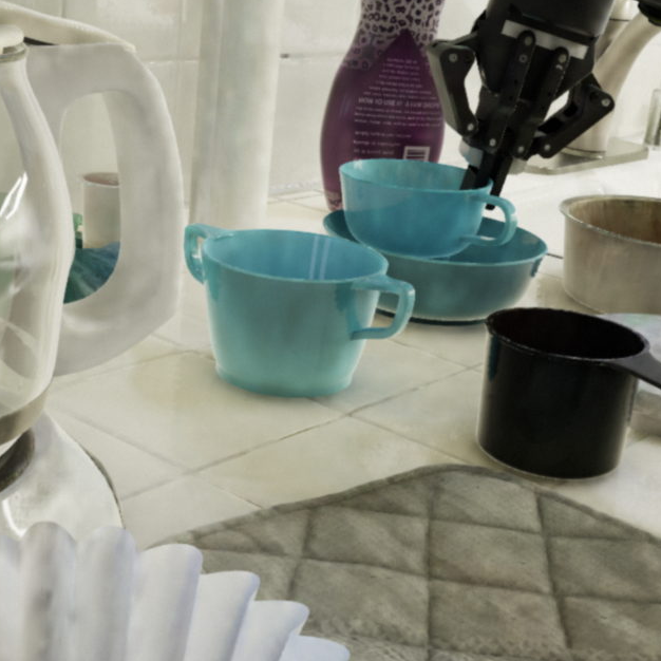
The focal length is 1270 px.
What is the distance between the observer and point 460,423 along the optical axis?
63.9 cm

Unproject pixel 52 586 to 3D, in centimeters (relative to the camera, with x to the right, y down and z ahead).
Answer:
(-7.6, 7.0, 34.9)

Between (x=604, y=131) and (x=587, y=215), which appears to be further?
(x=604, y=131)

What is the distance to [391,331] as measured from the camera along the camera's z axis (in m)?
0.63

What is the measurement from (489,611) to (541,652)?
2.7 cm

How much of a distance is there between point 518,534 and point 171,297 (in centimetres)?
16.6

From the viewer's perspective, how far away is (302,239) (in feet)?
2.31

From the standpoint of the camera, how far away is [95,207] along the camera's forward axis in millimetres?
869

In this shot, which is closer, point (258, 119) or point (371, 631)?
point (371, 631)

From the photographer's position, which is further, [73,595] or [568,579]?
[568,579]

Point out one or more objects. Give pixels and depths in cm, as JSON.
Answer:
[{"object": "large teal cup", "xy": [305, 340], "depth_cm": 63.0}, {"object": "black measuring cup", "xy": [561, 407], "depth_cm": 57.0}]

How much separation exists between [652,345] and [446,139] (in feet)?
2.08

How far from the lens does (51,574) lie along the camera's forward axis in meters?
0.35

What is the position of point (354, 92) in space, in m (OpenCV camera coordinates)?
(0.019, -0.187, 1.000)

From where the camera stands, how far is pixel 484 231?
877mm

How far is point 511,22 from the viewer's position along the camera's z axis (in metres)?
0.79

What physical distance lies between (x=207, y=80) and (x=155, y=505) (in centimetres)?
43.8

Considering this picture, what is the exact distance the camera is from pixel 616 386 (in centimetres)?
57.2
